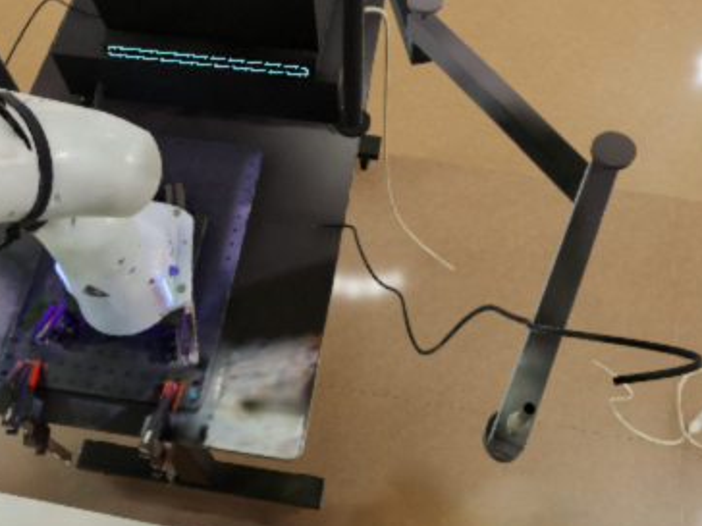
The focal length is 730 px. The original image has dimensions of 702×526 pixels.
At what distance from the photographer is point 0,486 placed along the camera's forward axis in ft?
5.802

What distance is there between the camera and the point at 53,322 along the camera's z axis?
1.032 meters

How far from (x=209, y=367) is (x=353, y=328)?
0.981 metres

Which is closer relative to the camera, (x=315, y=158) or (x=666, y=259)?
(x=315, y=158)

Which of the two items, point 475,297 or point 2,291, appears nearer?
point 2,291

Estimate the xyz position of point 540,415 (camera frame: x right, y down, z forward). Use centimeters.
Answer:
(48.9, 39.3, 188.1)

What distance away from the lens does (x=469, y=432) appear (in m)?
1.856

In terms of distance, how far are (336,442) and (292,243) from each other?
853mm

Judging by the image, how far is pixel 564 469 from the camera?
1.817 metres

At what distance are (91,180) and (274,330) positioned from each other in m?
0.438

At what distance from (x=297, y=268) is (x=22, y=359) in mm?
424

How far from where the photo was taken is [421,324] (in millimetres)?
1994

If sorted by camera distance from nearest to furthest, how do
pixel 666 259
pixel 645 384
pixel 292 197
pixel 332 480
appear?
1. pixel 292 197
2. pixel 332 480
3. pixel 645 384
4. pixel 666 259

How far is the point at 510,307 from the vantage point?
2023 millimetres

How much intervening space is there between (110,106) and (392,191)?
3.530 ft

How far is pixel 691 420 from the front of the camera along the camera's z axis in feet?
6.172

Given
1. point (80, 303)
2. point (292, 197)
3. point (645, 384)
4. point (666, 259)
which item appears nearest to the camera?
point (80, 303)

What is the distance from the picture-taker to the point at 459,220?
2152mm

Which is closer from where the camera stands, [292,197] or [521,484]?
[292,197]

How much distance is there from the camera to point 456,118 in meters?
2.330

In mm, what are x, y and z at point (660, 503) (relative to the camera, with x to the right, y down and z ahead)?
(753, 588, 1782)

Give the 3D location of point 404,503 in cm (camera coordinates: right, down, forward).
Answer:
(13.0, 59.1, 176.9)

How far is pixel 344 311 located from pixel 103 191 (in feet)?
4.395
